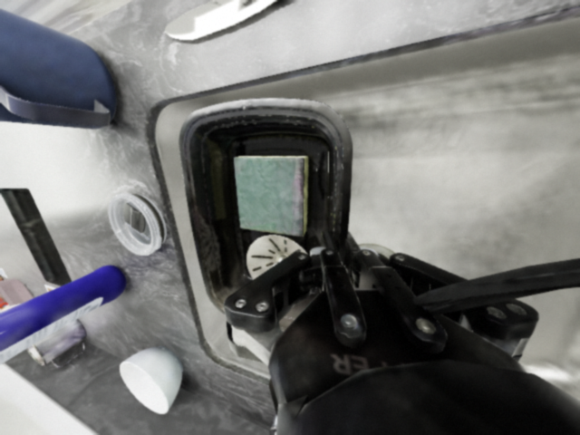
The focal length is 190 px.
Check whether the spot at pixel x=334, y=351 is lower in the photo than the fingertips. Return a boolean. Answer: True
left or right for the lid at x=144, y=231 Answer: Left
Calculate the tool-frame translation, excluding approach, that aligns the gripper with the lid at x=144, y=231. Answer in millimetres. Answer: Left by 252 mm, down by 33 mm
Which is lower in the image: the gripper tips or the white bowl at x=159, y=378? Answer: The white bowl at x=159, y=378
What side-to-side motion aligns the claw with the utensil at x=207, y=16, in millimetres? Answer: Left by 110 mm
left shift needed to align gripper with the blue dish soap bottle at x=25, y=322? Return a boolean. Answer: True
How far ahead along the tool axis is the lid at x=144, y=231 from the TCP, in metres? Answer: 0.089 m
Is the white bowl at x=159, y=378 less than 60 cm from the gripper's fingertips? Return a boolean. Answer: True
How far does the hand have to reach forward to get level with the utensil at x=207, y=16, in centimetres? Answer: 4.5 cm
